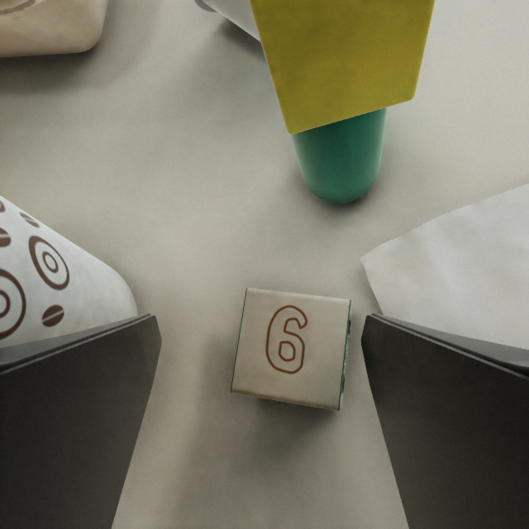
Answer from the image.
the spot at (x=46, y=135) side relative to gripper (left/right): left
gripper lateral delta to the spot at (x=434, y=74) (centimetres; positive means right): 6.4
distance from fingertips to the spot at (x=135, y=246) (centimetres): 7.6
